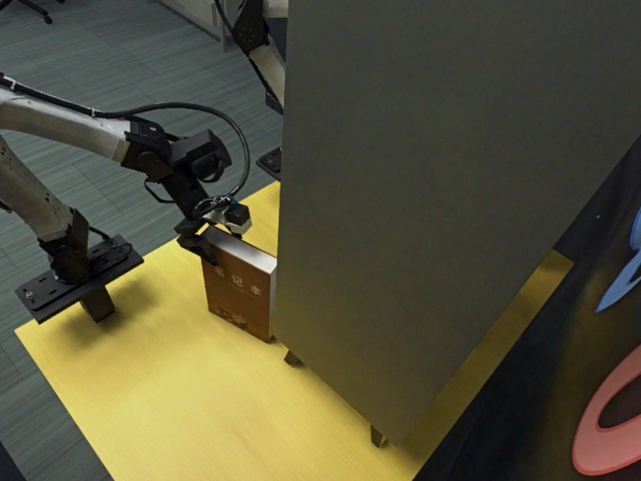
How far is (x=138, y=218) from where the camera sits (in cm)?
219.8

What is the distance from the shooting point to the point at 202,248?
800 mm

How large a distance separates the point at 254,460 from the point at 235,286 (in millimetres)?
337

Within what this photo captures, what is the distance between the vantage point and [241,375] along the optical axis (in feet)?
3.155

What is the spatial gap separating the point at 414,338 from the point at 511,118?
1.061 feet

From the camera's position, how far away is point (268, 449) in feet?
2.858

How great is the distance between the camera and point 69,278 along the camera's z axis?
875 millimetres

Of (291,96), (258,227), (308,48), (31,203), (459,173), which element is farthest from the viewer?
(258,227)

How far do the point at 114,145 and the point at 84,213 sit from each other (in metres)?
1.724

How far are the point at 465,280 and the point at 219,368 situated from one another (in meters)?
0.677

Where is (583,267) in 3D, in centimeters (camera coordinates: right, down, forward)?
(87.8, 9.1, 147.1)

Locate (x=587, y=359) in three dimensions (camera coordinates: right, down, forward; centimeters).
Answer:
(49.9, 22.2, 82.3)

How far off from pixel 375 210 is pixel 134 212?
1.996 meters

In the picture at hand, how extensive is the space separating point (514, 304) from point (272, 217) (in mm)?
699

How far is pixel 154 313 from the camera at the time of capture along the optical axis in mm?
1038

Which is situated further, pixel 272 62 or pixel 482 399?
pixel 482 399

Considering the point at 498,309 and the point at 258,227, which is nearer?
the point at 498,309

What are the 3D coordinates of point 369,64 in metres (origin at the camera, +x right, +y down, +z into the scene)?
(0.043, -0.155, 0.390)

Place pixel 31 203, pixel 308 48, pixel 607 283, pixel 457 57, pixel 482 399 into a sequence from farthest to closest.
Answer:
pixel 482 399, pixel 607 283, pixel 31 203, pixel 308 48, pixel 457 57

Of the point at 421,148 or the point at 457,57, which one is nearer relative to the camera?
the point at 457,57

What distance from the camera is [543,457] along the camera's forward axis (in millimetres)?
769

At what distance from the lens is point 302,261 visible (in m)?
0.658

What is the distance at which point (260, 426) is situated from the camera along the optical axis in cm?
89.7
